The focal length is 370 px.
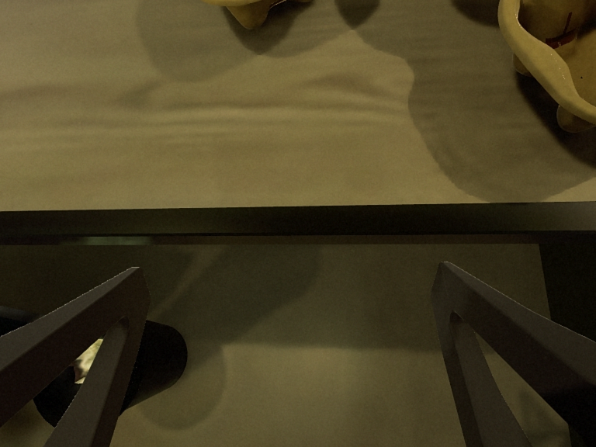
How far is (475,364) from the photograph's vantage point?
9.6cm

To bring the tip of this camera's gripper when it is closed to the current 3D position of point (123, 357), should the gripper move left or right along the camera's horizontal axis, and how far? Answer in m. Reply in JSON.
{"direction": "left", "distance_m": 0.045}

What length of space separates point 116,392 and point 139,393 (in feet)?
2.480

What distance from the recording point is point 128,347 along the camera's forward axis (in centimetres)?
10.3

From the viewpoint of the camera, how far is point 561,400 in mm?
61

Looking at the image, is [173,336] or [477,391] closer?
[477,391]

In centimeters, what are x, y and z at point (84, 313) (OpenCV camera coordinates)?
(-4.8, 2.0, 8.3)

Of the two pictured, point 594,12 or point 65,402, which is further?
point 65,402

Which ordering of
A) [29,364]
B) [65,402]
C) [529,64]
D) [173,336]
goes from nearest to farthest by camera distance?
1. [29,364]
2. [529,64]
3. [65,402]
4. [173,336]

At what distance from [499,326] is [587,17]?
24.2 cm

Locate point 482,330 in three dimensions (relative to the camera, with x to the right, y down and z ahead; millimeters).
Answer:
(42, 25, 85)

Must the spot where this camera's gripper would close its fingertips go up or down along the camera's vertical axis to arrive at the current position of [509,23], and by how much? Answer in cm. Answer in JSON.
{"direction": "up", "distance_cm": 11.7}

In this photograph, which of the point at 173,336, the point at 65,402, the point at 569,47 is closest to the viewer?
the point at 569,47

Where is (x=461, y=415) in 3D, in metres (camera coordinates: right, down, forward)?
(0.042, 0.050, 0.096)

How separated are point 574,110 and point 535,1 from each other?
0.076 metres

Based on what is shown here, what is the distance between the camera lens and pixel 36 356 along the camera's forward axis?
0.069 meters

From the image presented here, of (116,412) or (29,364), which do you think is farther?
(116,412)

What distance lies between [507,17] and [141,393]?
2.738 ft

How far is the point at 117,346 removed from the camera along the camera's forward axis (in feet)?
0.331

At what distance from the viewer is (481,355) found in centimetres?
9.7

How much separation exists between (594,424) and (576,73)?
0.773 feet

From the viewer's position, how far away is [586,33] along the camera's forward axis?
225mm

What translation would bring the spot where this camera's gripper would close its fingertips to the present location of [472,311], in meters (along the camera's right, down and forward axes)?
(0.045, 0.004, -0.026)

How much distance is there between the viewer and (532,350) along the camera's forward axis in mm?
68

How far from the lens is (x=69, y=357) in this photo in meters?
0.078

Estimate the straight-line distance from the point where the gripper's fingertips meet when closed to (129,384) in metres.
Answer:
1.016

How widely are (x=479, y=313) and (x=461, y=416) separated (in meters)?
0.031
